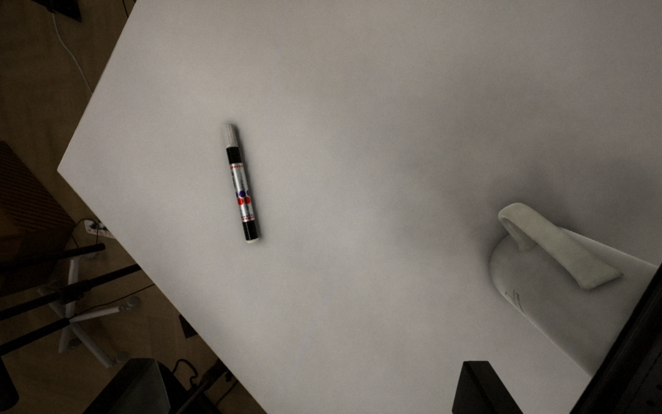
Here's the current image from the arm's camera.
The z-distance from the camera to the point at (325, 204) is 278 millimetres.
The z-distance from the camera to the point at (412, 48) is 234 millimetres.
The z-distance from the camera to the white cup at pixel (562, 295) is 148 millimetres.
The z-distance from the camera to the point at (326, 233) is 282 millimetres.
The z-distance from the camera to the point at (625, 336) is 110 millimetres.
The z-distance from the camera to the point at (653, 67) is 192 millimetres.
